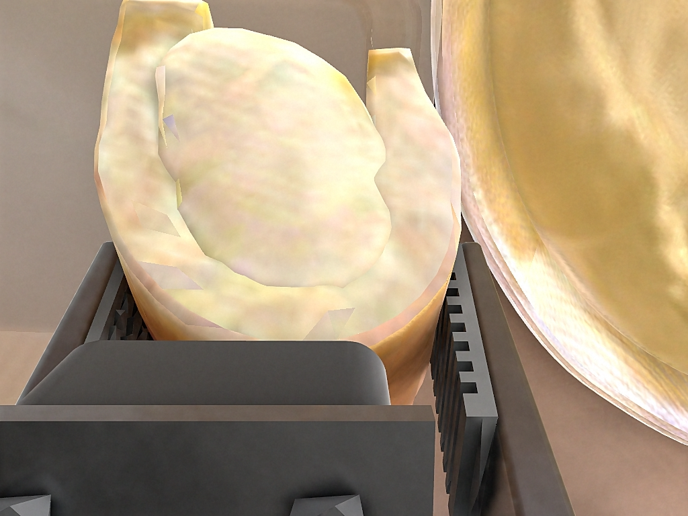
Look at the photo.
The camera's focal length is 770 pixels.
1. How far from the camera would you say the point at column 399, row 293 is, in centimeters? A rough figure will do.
11 cm
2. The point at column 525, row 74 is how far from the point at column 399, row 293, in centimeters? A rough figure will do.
10 cm
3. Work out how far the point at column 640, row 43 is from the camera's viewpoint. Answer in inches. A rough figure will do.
7 in
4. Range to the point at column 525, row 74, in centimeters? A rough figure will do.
19 cm
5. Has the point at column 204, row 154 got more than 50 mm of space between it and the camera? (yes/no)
yes
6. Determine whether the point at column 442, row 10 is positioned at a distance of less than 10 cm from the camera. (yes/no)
no
